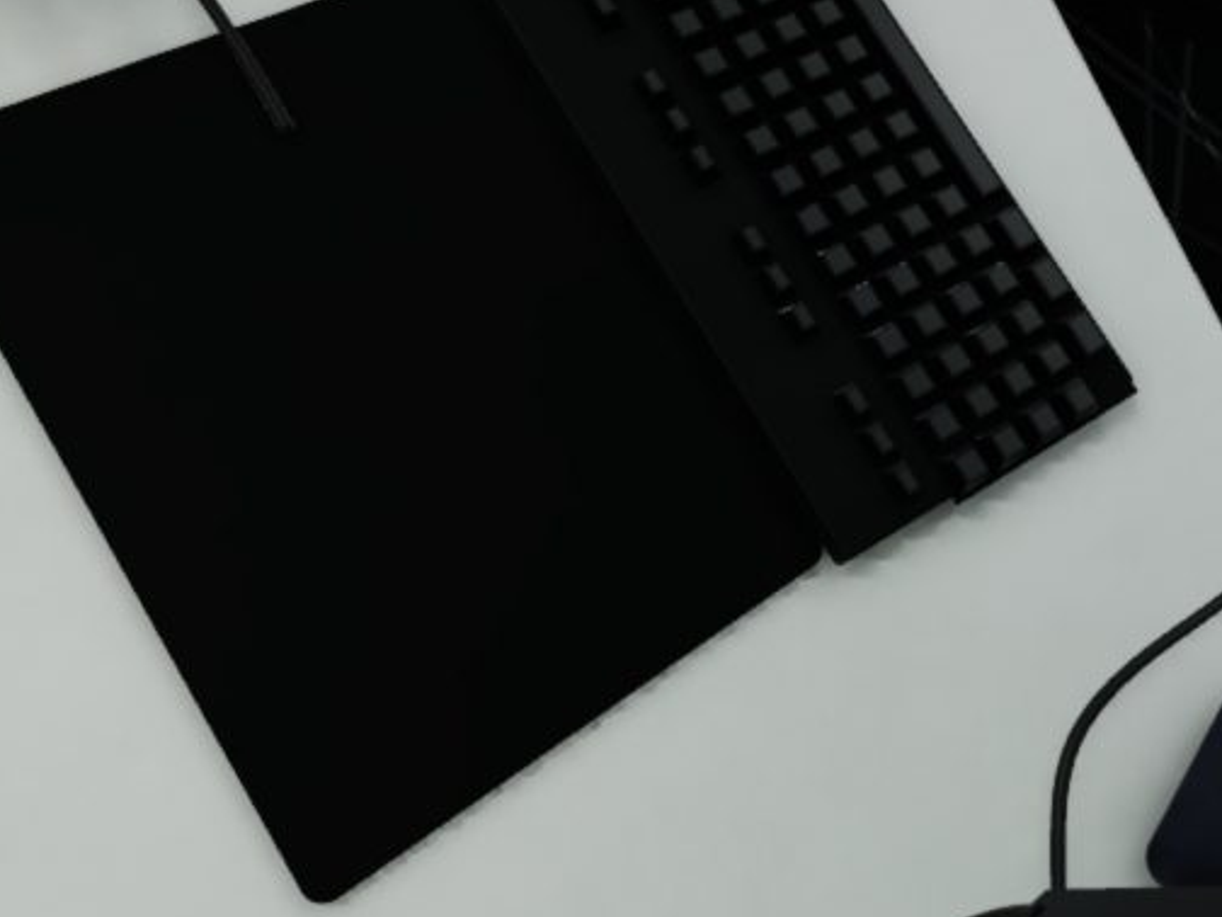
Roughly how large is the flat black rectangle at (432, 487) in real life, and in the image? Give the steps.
Actual size ≈ 30.1 cm
Opposite edges: (185, 43), (570, 734)
Size in the image = √((570 - 185)² + (734 - 43)²) = 791 px
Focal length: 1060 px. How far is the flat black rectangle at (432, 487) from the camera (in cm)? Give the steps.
Distance = focal length × actual size / size in the image = 1060 × 30.1 / 791 = 40.3 cm
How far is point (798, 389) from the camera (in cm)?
41.7
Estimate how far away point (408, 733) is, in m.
0.368
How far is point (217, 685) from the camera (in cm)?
35.9
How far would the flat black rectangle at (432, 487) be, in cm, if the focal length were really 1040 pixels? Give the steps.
Distance = focal length × actual size / size in the image = 1040 × 30.1 / 791 = 39.6 cm
